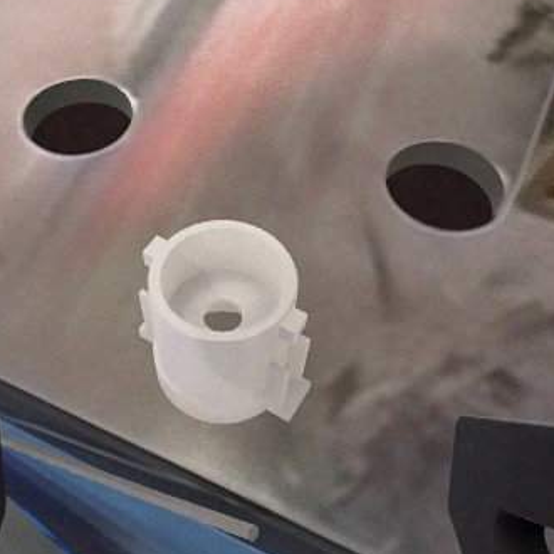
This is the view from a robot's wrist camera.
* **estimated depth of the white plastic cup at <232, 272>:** 6.8 in
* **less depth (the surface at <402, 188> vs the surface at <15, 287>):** the surface at <15, 287>
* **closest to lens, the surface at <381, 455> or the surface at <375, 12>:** the surface at <381, 455>
